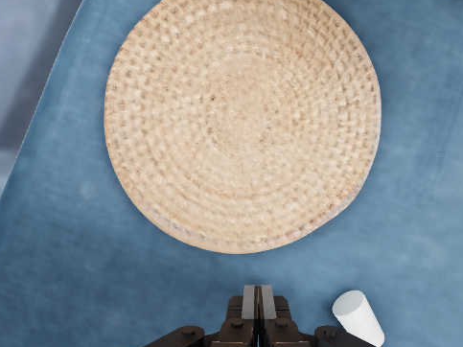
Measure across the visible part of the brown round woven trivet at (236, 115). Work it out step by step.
Real span ≈ 15.6 cm
Edges: (124, 190), (356, 35)
Span in the image = sqrt((356 - 124)^2 + (190 - 35)^2) = 279 px
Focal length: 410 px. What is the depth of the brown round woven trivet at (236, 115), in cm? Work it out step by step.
Distance from the camera = focal length * real span / span in the image = 410 * 15.6 / 279 = 22.9 cm
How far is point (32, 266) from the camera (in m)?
0.227
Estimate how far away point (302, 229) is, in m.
0.229
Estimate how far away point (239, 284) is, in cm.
23.5
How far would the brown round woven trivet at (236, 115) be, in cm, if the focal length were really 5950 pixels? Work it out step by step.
Distance from the camera = focal length * real span / span in the image = 5950 * 15.6 / 279 = 332.7 cm
